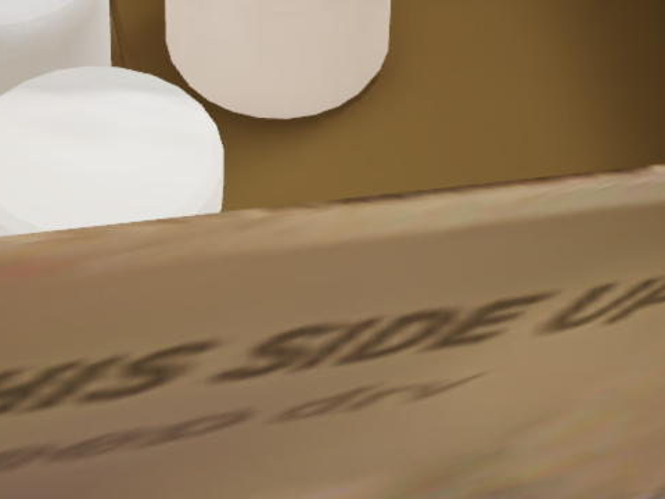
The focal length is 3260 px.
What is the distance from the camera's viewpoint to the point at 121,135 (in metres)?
0.930

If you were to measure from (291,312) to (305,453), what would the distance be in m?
0.059

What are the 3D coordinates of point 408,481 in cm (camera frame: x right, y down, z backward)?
(2.1, 6.5, -91.8)

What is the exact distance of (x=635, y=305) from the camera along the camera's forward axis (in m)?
0.879

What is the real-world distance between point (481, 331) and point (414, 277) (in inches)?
1.23

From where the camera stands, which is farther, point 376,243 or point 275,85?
point 275,85

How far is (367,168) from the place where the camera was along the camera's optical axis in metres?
1.016

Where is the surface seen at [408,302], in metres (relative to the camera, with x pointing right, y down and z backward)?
(0.020, 0.014, -0.862)

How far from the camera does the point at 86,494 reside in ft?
2.942

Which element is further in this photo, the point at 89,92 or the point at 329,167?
the point at 329,167

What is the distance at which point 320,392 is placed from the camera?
88.3 centimetres

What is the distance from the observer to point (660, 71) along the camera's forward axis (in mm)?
1050

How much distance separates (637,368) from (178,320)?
13.4 centimetres

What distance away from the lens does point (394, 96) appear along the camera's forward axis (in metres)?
1.039

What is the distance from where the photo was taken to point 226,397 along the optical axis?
877 mm

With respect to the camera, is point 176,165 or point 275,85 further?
point 275,85

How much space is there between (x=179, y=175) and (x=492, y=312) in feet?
0.347

